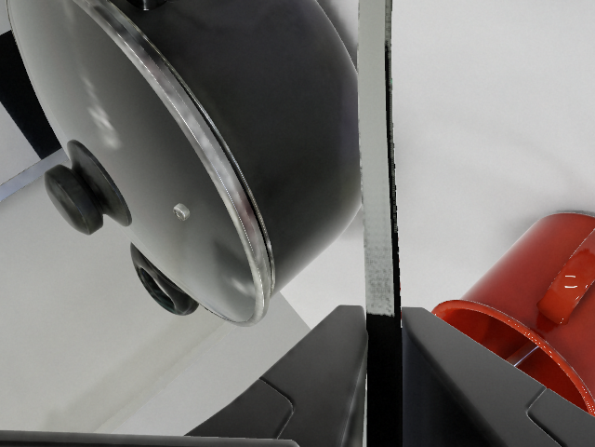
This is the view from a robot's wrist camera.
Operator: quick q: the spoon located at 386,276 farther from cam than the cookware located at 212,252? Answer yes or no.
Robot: no
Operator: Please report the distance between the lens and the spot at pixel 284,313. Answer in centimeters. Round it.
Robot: 122
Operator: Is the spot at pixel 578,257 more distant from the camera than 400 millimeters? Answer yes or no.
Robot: no
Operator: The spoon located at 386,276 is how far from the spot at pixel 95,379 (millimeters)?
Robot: 1266
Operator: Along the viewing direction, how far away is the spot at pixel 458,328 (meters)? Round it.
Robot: 0.34
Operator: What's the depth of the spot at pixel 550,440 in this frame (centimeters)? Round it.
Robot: 6
